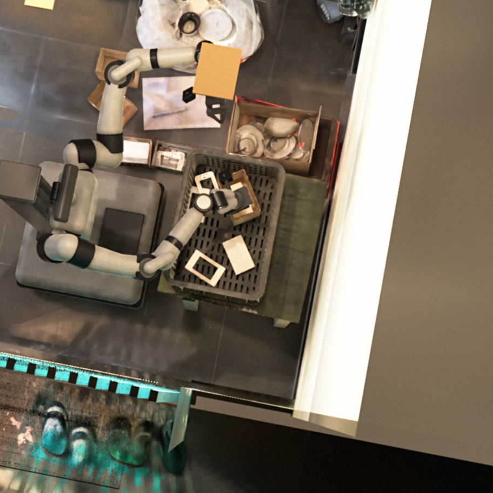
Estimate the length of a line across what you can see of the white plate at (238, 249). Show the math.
Real span: about 12.0 cm
Edges: (231, 239), (245, 271)
Apparent span = sqrt((245 - 231)^2 + (271 - 239)^2) = 35 px
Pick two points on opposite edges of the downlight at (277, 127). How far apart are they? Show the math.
Real span: about 11.9 cm
Edges: (264, 127), (297, 129)
Apparent span = sqrt((297 - 264)^2 + (129 - 127)^2) = 33 px
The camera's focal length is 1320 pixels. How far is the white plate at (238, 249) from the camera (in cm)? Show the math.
Distance = focal length * real span / apparent span = 1320 * 12.0 / 35 = 452.6 cm
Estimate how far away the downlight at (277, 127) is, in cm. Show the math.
Distance = focal length * real span / apparent span = 1320 * 11.9 / 33 = 476.0 cm
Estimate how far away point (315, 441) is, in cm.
497.6
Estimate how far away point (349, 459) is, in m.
4.965
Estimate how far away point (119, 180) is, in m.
4.964
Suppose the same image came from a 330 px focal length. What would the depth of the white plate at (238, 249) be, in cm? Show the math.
Distance = focal length * real span / apparent span = 330 * 12.0 / 35 = 113.1 cm
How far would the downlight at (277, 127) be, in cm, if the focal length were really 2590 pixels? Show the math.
Distance = focal length * real span / apparent span = 2590 * 11.9 / 33 = 934.0 cm
